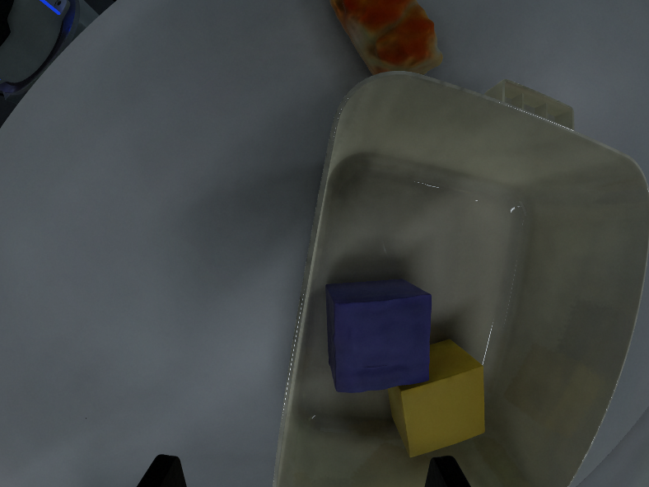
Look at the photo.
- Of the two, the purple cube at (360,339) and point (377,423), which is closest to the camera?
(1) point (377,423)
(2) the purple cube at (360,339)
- 2
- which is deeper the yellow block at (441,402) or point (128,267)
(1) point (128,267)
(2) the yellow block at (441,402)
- 1
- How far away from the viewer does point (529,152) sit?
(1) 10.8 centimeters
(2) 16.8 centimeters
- 2
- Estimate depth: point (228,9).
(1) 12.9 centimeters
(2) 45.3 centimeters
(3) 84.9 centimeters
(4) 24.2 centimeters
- 4
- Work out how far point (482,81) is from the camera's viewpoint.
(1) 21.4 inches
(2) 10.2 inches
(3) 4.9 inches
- 2
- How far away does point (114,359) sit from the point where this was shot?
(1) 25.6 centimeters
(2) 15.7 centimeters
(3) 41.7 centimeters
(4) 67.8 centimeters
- 1
